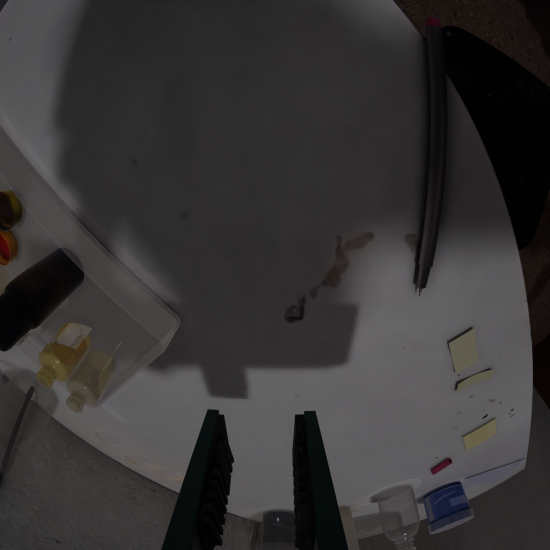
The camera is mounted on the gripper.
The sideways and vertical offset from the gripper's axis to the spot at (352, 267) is 4.6 cm right and 4.3 cm up.
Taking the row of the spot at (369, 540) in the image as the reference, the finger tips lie above it.
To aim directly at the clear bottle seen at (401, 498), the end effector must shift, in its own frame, down.
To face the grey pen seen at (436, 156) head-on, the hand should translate 8.1 cm right and 10.3 cm up.
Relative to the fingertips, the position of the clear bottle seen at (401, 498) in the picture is lower.
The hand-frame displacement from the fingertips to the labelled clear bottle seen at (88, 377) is 12.0 cm left, 2.8 cm down and 5.2 cm forward.
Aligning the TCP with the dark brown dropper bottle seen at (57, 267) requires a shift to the left.
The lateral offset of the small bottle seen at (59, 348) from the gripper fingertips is 13.3 cm left.
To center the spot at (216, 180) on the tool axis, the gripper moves 2.3 cm left and 8.7 cm up.
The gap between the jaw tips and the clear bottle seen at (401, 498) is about 35.3 cm.
